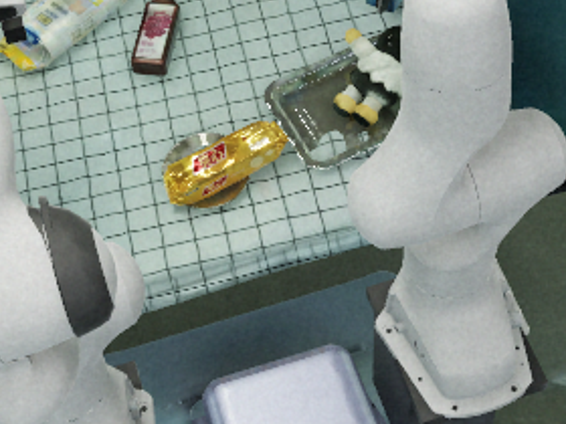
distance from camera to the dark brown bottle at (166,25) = 1.96 m.
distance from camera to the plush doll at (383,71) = 1.86 m.
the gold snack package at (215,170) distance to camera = 1.80 m.
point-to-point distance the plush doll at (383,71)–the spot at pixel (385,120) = 0.08 m.
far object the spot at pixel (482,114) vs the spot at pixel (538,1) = The spot at pixel (538,1).
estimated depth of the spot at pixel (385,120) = 1.89 m.
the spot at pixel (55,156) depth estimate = 1.89 m.
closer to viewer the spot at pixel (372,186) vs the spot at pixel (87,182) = The spot at pixel (372,186).
